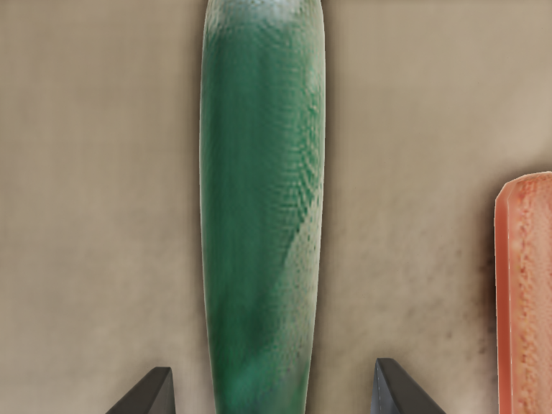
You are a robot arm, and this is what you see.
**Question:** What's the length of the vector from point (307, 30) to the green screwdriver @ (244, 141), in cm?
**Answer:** 2 centimetres

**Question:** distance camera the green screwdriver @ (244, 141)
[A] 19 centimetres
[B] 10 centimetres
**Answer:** B

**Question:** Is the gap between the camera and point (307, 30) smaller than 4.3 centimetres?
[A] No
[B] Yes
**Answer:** A

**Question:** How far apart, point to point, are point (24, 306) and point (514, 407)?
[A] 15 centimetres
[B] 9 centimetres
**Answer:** B

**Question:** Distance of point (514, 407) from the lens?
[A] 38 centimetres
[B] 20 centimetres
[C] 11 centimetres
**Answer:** C

